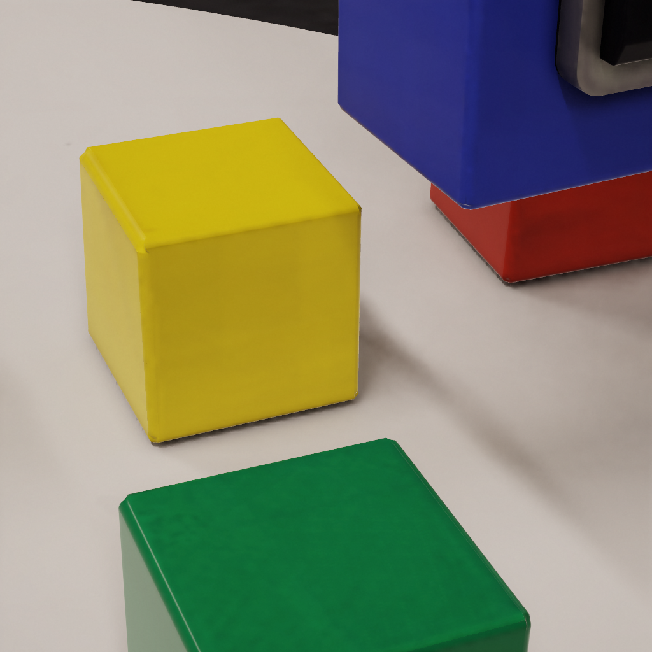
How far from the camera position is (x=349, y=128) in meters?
0.494

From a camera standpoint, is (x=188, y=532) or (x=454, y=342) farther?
(x=454, y=342)

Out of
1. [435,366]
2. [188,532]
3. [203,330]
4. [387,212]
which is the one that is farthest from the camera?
[387,212]

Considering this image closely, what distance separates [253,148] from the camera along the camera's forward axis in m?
0.367

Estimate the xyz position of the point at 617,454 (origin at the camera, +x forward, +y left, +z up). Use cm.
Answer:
(35.6, -6.4, -2.8)

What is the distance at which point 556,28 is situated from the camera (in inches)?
10.20

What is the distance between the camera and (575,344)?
39.4 centimetres

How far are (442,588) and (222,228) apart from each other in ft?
0.383

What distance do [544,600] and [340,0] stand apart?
12.1cm

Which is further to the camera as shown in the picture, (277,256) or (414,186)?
(414,186)

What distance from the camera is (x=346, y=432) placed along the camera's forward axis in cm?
36.1

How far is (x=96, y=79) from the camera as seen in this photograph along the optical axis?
20.51 inches

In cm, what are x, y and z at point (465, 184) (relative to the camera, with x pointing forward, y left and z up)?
(26.6, -2.3, 2.3)

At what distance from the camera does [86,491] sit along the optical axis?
1.119 ft

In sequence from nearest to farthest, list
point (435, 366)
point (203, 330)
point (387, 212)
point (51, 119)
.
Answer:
point (203, 330), point (435, 366), point (387, 212), point (51, 119)

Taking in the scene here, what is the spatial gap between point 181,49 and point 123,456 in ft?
0.744

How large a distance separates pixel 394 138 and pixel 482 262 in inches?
5.71

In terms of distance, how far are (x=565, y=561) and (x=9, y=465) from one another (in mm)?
119

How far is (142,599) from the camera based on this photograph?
0.255 m

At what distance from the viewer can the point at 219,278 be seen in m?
0.339

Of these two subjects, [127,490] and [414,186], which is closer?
[127,490]

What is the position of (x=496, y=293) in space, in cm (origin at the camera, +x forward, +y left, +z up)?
(41.3, -4.3, 0.8)
